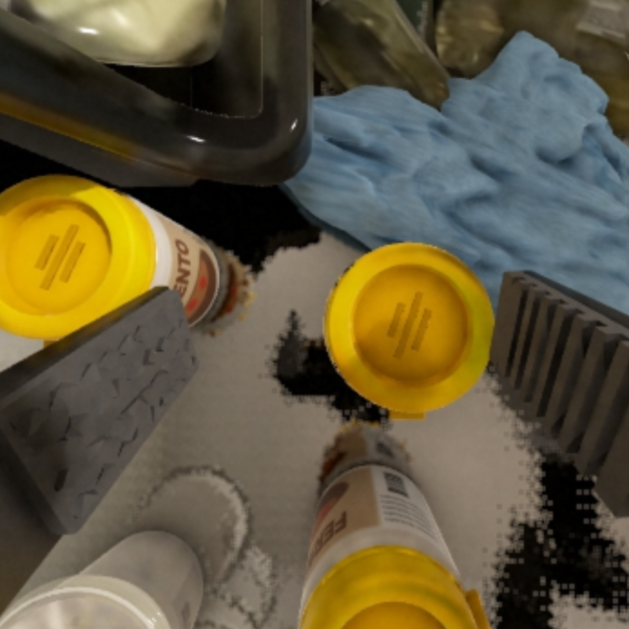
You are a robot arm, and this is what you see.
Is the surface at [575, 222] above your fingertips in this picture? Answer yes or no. yes
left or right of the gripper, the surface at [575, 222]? right
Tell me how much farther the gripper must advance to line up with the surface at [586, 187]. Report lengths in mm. roughly 68 millimetres
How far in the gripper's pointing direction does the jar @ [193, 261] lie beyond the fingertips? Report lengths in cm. roughly 5.6 centimetres
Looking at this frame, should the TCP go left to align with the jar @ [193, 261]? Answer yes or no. yes
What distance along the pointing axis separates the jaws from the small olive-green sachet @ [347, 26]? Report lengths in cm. roughly 13.6 centimetres
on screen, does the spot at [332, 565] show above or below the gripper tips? below
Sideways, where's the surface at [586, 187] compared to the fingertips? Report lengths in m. 0.106 metres to the right
